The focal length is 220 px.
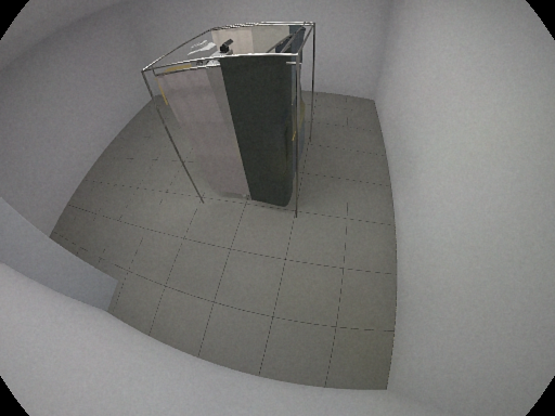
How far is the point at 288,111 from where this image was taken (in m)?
1.573

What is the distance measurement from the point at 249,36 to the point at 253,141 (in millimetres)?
1360

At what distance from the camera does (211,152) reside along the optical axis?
6.800 ft

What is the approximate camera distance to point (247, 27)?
1848 millimetres

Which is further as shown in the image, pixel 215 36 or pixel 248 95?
pixel 215 36

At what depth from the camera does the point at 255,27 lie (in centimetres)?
183.7

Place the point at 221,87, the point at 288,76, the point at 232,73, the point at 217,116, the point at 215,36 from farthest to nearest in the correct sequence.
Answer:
the point at 215,36, the point at 217,116, the point at 221,87, the point at 288,76, the point at 232,73

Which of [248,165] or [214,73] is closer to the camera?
[214,73]

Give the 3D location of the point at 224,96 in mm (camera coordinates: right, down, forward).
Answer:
(-401, -847, 1528)

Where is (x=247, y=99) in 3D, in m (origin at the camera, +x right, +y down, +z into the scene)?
(-0.209, -0.763, 1.430)

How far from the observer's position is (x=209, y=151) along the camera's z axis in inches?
81.70

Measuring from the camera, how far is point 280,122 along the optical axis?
1.539 metres

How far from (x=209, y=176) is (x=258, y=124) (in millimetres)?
1054

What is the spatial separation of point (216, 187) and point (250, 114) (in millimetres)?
1237

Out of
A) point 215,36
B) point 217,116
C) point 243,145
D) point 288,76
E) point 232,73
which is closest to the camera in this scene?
point 232,73

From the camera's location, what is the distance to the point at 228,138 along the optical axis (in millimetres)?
1901

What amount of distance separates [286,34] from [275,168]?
4.855ft

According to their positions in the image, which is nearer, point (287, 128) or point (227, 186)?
point (287, 128)

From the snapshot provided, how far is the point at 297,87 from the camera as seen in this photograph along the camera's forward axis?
123.6cm

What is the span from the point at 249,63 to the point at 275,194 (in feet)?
4.399

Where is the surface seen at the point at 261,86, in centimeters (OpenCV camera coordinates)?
(-10.3, -79.7, 131.0)

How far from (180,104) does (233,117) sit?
0.522 m

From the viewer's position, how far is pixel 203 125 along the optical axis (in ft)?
5.923
